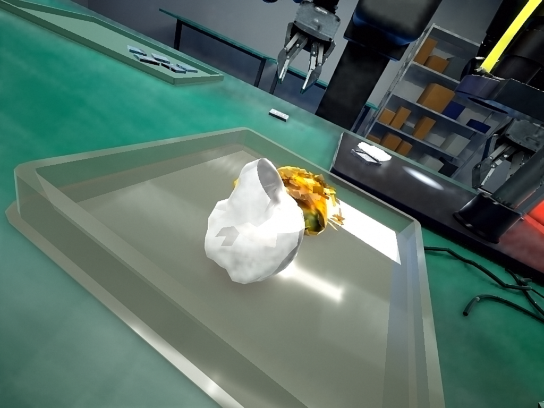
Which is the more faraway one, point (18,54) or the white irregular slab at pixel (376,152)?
That would be the white irregular slab at pixel (376,152).
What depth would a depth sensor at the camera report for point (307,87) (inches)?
It's about 17.8 inches away.
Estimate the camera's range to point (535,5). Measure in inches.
I'd estimate 11.2 inches.
